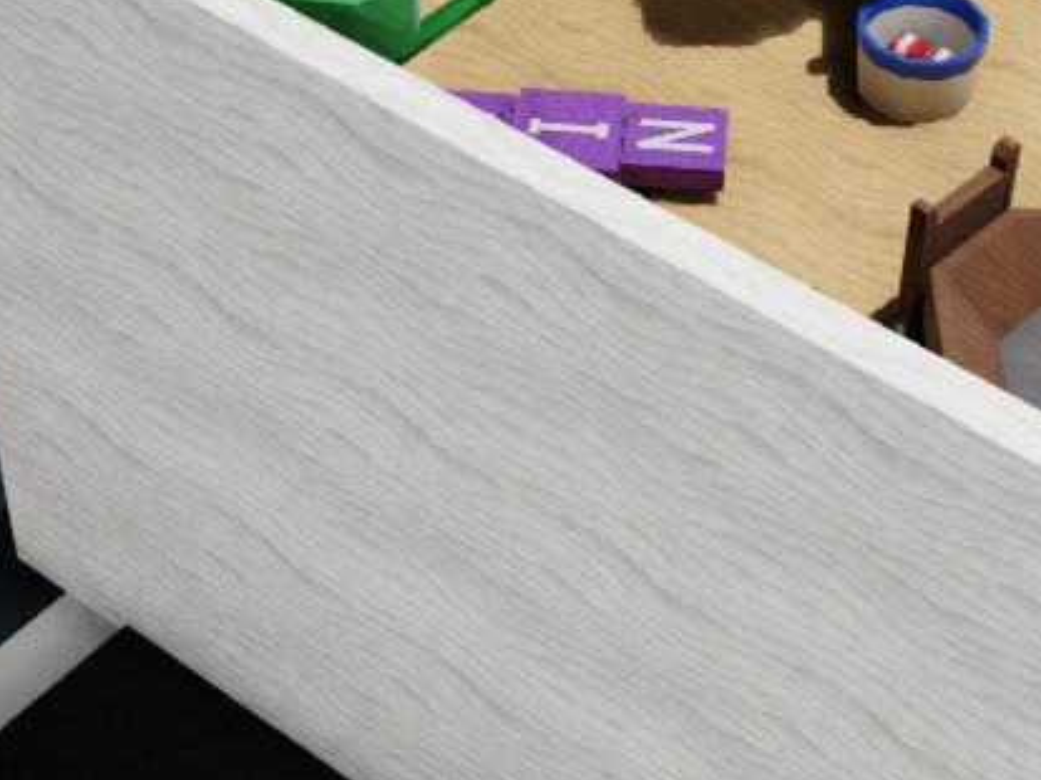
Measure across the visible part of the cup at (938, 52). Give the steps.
Actual size ≈ 4.7 cm
Edge pixels: (857, 52), (985, 52)
Size in the image = 985 − 857 = 128 px
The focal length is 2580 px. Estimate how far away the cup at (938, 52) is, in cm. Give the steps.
Depth = focal length × actual size / size in the image = 2580 × 4.7 / 128 = 94.7 cm
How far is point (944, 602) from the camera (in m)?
0.50
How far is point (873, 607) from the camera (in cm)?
51.7
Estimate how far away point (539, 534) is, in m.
0.58
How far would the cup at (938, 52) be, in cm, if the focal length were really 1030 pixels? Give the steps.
Depth = focal length × actual size / size in the image = 1030 × 4.7 / 128 = 37.8 cm
